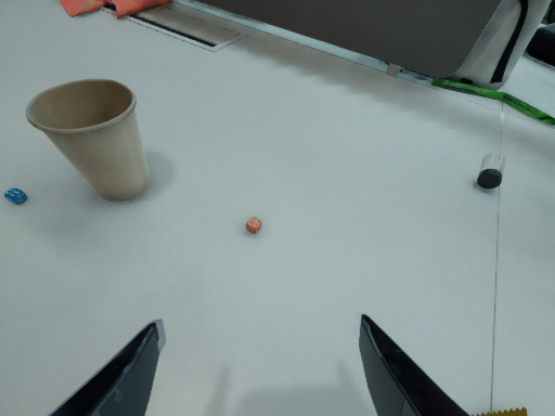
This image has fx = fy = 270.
**Question:** hey which is further back, the spot at pixel (x=372, y=246) or the green strap located at (x=539, y=115)
**Answer:** The green strap located at (x=539, y=115)

**Question:** Which is nearer in depth, the brown paper cup located at (x=121, y=170) or the small bottle located at (x=495, y=163)?
**Answer:** The brown paper cup

**Question:** Find the distance between the blue die located at (x=17, y=197) and the camera.
**Answer:** 25.6 cm

**Question:** Based on this photo, what's the distance between the brown paper cup located at (x=121, y=170) and the blue die located at (x=17, y=197)?
**Answer:** 10.8 cm

**Question:** Can you tell me whether the spot at pixel (x=190, y=5) or the spot at pixel (x=292, y=265) is closer to the camera?
**Answer:** The spot at pixel (x=292, y=265)

